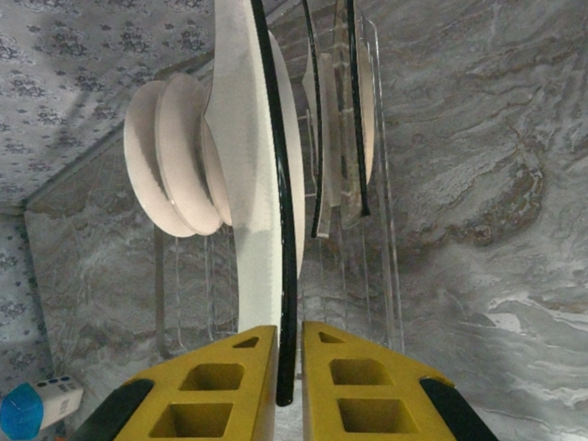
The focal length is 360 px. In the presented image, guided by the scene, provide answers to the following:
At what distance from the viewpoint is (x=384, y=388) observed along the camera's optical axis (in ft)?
0.200

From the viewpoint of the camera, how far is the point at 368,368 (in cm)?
7.3

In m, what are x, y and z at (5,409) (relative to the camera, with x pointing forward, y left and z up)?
(0.653, 0.523, -0.343)

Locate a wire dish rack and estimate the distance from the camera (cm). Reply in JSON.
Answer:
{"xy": [386, 270], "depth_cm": 34.5}

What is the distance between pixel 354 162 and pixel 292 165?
23.4 centimetres

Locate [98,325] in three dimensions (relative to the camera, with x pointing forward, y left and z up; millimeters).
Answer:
(721, 394, -210)

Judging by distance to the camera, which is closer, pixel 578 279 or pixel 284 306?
pixel 284 306

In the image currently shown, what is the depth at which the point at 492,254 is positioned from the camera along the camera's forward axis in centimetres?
40.1

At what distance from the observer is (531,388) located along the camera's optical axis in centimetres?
38.2

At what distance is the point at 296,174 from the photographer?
14.1cm

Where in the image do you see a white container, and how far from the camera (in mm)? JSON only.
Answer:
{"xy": [55, 398], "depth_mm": 685}

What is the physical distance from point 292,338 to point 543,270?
399mm

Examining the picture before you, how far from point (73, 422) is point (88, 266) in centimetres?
32.8

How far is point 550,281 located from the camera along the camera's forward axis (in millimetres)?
375

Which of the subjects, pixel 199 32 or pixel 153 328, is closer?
pixel 199 32

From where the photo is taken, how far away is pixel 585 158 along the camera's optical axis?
363 millimetres

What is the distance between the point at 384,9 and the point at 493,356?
44.9 centimetres

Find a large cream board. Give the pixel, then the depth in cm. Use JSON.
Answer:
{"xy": [268, 265], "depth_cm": 19.5}

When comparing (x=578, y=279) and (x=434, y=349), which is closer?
(x=578, y=279)

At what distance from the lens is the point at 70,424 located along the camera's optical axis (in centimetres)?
75.5
